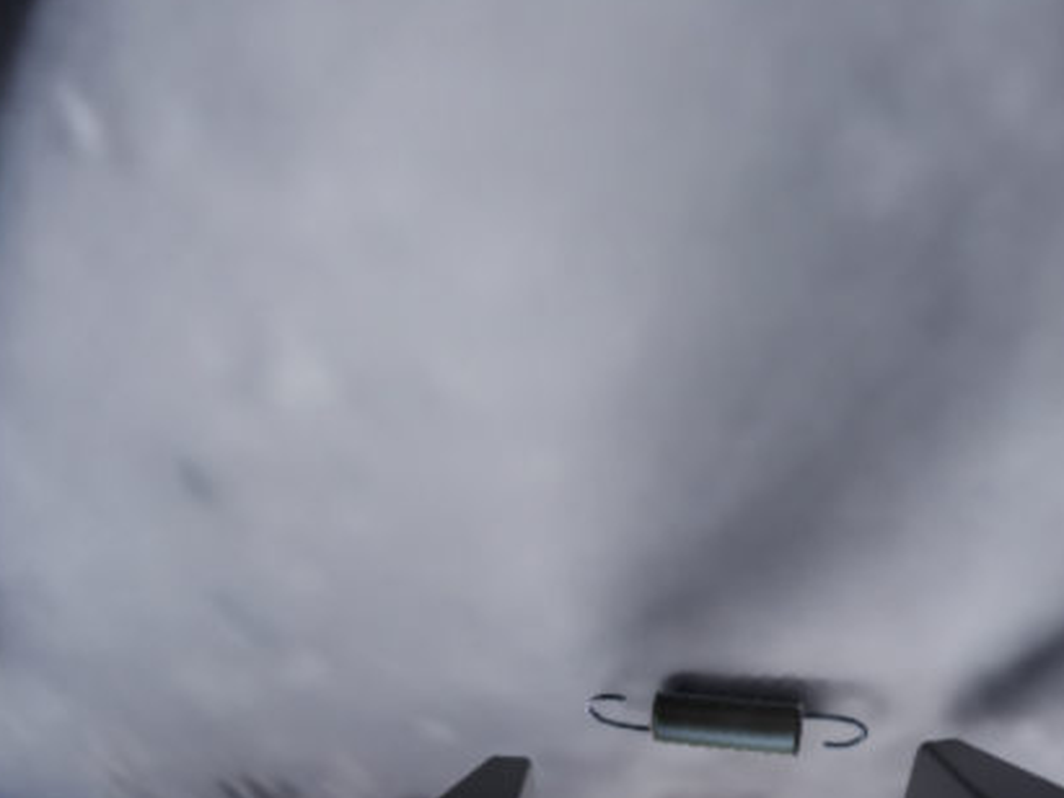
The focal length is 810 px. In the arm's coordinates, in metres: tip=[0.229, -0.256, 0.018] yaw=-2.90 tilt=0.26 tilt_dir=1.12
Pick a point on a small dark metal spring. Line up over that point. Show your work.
Small dark metal spring: at (695, 711)
Where the gripper would land: (731, 748)
Gap right in the picture ≈ -0.004 m
Gap up in the picture ≈ 0.003 m
Picture right, in the arm's axes = (cos(yaw), sin(yaw)) = (cos(-2.90), sin(-2.90)) = (-0.971, -0.239)
Picture up, in the arm's axes = (-sin(yaw), cos(yaw)) = (0.239, -0.971)
Move = gap right × picture right + gap up × picture up = -0.004 × (-0.971, -0.239) + 0.003 × (0.239, -0.971) = (0.005, -0.002) m
Goal = tip + move = (0.229, -0.256) + (0.005, -0.002) = (0.234, -0.258) m
Length of the move = √(0.005² + (-0.002)²) = 0.005 m
Lined up before moving (within 0.02 m)? 0.005 < 0.02, so yes
